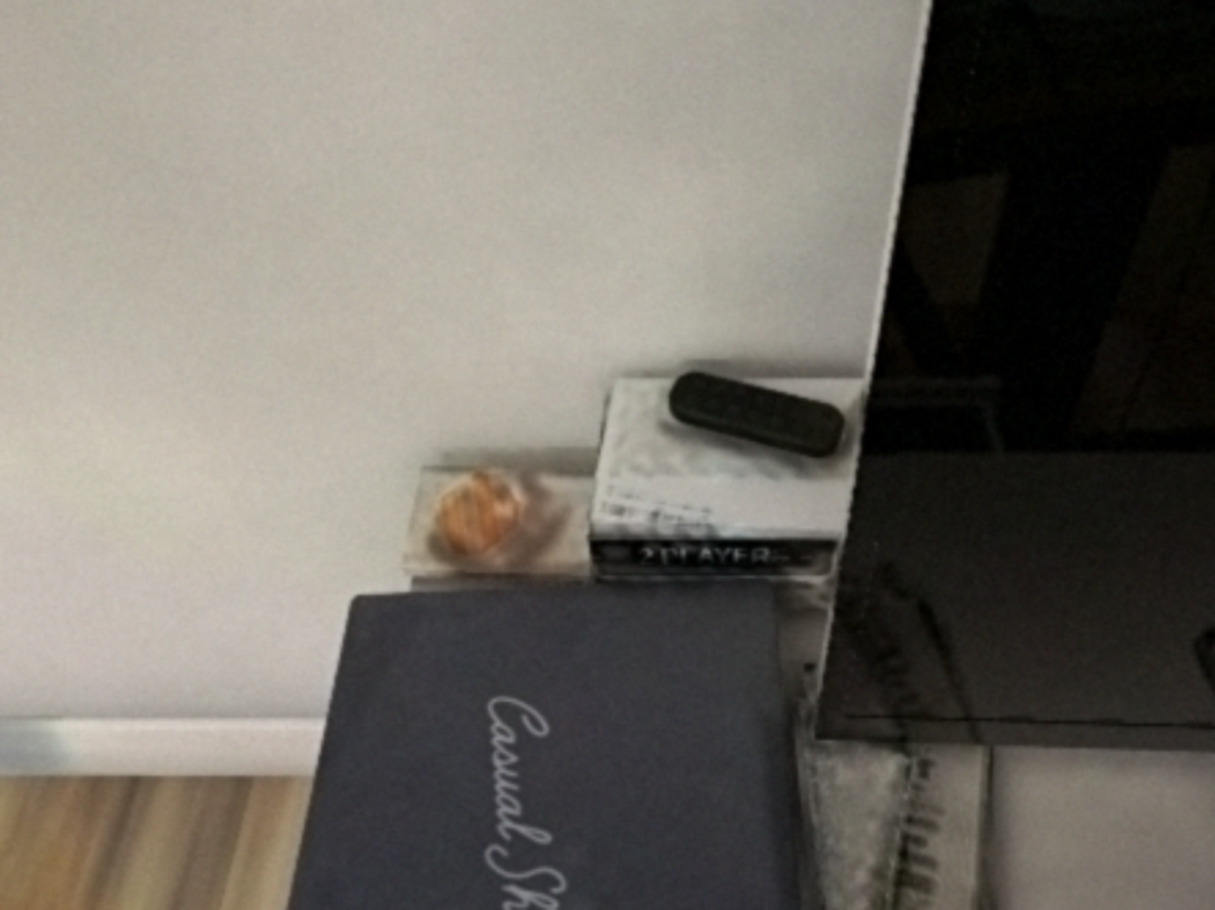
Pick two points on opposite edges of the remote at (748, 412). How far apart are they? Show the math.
Physical span ≈ 11.4 cm
Edges: (669, 393), (844, 436)
Span in pixels = sqrt((844 - 669)^2 + (436 - 393)^2) = 180 px
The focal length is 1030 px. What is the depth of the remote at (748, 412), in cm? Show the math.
Distance from the camera = focal length * physical span / span in pixels = 1030 * 11.4 / 180 = 65.2 cm
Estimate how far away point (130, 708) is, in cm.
117.5
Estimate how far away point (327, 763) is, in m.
0.598
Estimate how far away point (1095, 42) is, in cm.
26.9
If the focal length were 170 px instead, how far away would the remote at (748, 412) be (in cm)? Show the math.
Distance from the camera = focal length * physical span / span in pixels = 170 * 11.4 / 180 = 10.8 cm
